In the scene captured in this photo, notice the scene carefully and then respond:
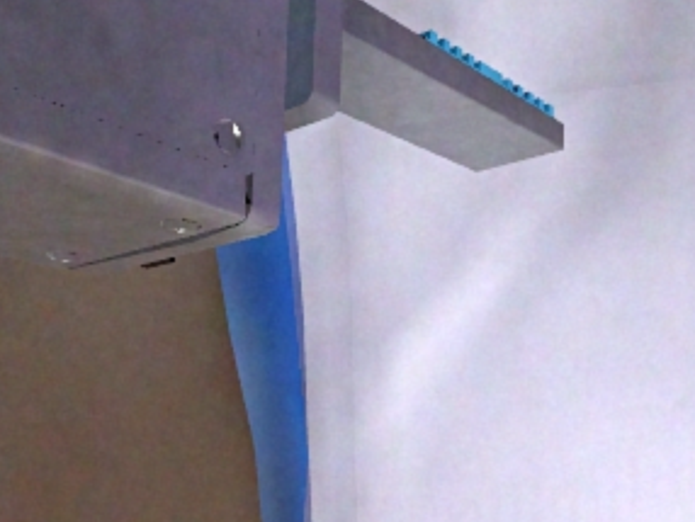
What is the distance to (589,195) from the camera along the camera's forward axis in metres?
0.259

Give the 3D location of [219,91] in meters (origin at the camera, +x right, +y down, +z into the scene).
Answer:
(-0.016, -0.021, 0.128)

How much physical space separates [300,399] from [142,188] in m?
0.162

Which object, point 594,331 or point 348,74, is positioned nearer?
point 348,74

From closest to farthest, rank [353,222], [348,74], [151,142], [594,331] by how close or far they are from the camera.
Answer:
[151,142]
[348,74]
[594,331]
[353,222]

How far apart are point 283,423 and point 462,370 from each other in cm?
5.2

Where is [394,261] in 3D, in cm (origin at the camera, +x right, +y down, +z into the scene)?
(1.3, 0.0, 27.1)

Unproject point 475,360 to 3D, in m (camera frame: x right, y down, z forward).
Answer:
(0.033, 0.026, 0.257)

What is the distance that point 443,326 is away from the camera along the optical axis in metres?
0.262

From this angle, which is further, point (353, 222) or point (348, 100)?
point (353, 222)

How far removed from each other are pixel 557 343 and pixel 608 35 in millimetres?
81

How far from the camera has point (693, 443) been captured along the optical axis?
0.774ft

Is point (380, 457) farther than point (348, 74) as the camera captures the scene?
Yes

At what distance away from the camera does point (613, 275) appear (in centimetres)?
25.2

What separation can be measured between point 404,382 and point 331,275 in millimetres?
37

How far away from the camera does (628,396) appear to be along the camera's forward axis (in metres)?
0.243

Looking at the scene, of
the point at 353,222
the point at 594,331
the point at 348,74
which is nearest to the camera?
the point at 348,74

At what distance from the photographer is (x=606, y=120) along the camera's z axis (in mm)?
262

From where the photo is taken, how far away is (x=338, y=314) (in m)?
0.273

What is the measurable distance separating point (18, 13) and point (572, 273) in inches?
6.94

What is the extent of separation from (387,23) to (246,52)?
1.94 inches

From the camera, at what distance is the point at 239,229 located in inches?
5.21

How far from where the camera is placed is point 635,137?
0.849 feet
